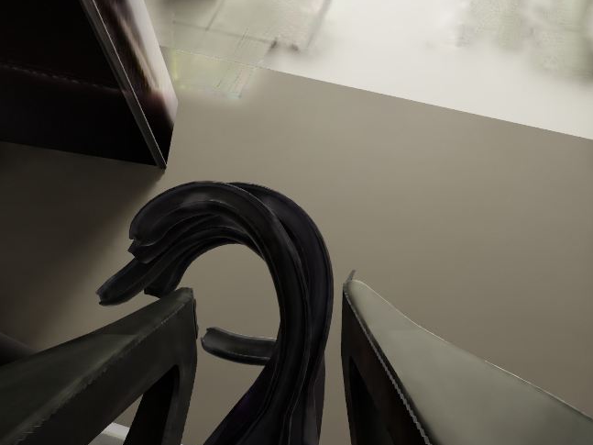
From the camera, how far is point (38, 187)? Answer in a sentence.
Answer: It's roughly 1.59 meters from the lens.
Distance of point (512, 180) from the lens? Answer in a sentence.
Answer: That's 1.58 meters.
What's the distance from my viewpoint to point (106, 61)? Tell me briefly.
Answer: Roughly 1.21 meters from the viewpoint.
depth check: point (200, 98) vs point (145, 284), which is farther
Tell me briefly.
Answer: Farther: point (200, 98)
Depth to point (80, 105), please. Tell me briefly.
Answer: Depth: 1.40 meters.
